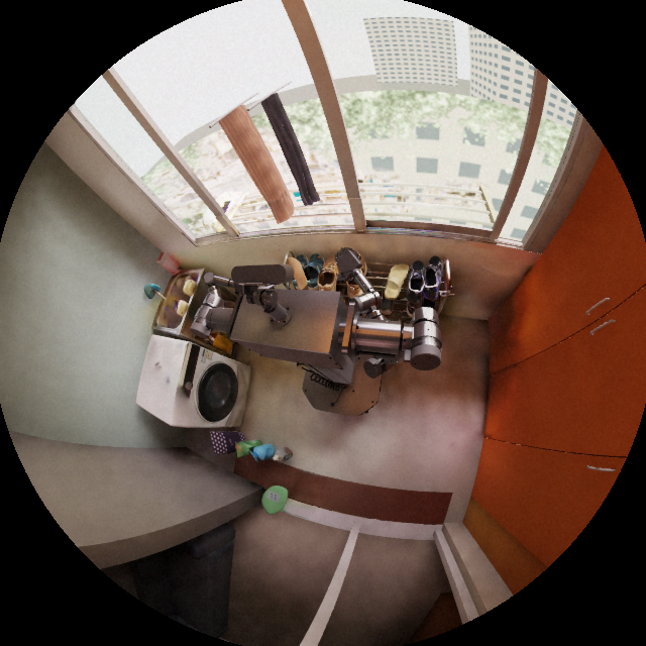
Could you check which is nearer to the camera, the purple polka-dot bag at (219, 443) or the pale yellow slipper at (395, 290)?
Answer: That's the pale yellow slipper.
Judging from the image, how far is the white washing machine at (176, 392) from the purple polka-dot bag at (219, 443) (centimeters)?
Answer: It comes to 60.8 cm.
The white washing machine at (176, 392) and the black sneaker at (430, 293): which is further from the camera?
Answer: My answer is the white washing machine.
How far does the spot at pixel (74, 294) lie from the point of view of this shot (centimeters)?
Answer: Approximately 90.9 cm.
